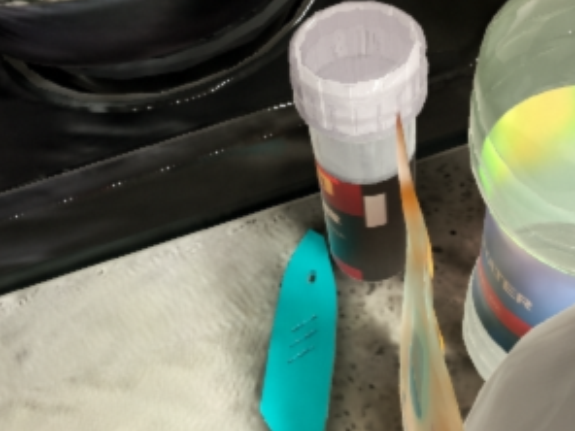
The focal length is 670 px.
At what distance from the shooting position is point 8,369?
337 millimetres

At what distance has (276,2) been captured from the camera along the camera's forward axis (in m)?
0.374

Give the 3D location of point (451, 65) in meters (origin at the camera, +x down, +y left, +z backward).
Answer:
(-0.076, -0.082, -0.334)

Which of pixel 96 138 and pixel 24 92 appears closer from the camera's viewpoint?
pixel 96 138

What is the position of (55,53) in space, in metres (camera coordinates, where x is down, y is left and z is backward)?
(-0.084, 0.120, -0.338)

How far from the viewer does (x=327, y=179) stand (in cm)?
27.6

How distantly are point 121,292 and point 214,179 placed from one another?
0.259 feet

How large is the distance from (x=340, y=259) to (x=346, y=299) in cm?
2.2

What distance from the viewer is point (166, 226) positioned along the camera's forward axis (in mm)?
361

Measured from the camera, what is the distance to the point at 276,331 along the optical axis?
31.9cm

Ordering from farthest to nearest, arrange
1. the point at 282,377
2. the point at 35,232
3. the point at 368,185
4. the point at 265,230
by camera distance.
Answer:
1. the point at 265,230
2. the point at 35,232
3. the point at 282,377
4. the point at 368,185

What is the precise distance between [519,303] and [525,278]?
1.8cm

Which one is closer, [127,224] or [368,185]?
[368,185]

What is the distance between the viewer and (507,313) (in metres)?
0.244

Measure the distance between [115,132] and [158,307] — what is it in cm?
9.6

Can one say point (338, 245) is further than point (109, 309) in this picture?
No

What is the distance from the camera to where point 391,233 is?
298 mm

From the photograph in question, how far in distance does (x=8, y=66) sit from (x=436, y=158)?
25.9 centimetres

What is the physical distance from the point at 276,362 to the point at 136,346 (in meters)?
0.074

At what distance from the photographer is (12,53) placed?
0.352 meters

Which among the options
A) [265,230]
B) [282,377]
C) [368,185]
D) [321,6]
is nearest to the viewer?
[368,185]

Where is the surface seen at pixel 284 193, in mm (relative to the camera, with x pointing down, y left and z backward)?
(-12, 2, -369)

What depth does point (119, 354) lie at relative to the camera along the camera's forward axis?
0.333 m
